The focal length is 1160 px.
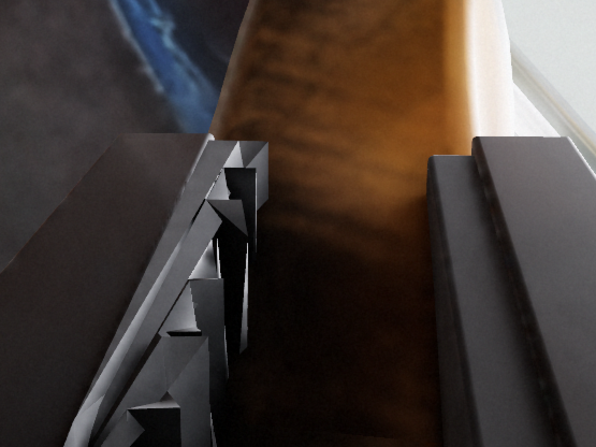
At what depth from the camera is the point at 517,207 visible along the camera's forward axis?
2.50 inches

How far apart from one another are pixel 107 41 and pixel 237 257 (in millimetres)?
287

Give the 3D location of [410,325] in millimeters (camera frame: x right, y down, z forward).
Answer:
(6, 6, 65)

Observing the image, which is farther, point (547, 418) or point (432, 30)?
point (432, 30)

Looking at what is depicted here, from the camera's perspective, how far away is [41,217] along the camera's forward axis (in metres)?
0.309

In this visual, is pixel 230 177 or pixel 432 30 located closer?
pixel 230 177

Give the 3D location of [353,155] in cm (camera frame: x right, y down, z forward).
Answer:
(0.4, -0.5, 8.3)

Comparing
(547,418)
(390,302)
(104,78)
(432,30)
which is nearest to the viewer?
(547,418)

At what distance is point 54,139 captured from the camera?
32.2cm

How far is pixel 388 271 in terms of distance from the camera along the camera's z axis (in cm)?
7.0

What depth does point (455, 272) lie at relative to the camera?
5.7 centimetres

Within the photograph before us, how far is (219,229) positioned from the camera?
0.208 feet

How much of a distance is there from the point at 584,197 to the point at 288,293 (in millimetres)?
18

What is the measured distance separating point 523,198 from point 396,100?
0.086 feet

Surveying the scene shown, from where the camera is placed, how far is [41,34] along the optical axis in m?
0.341

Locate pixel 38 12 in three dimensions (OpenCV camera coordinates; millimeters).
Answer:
(-77, -63, 345)

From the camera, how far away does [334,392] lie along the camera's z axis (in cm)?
6.1

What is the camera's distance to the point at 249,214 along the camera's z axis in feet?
0.232

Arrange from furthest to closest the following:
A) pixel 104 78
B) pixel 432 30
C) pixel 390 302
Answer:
pixel 104 78, pixel 432 30, pixel 390 302

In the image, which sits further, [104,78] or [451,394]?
[104,78]

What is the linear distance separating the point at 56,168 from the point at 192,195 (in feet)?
0.852

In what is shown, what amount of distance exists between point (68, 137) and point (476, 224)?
27.0 cm
